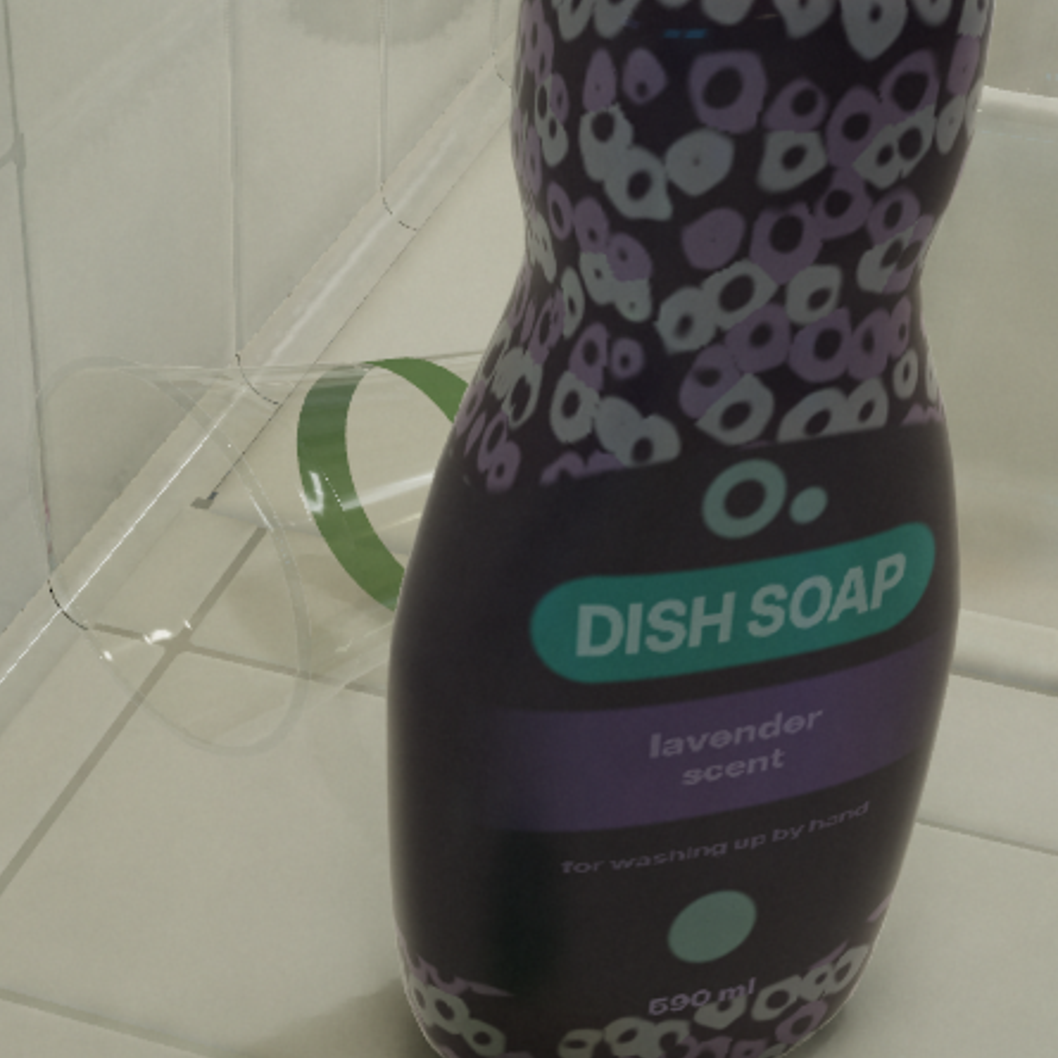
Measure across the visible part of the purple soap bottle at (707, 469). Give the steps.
Physical size: about 8.3 cm
Endpoints: (454, 419), (958, 520)
Apparent size = sqrt((958 - 454)^2 + (520 - 419)^2) = 514 px
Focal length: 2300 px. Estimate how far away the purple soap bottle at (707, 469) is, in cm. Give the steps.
Depth = focal length * physical size / apparent size = 2300 * 8.3 / 514 = 37.1 cm
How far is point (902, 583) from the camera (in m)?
0.36
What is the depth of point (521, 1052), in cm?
40.3
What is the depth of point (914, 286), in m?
0.33
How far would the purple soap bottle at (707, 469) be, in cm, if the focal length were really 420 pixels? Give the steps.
Depth = focal length * physical size / apparent size = 420 * 8.3 / 514 = 6.8 cm
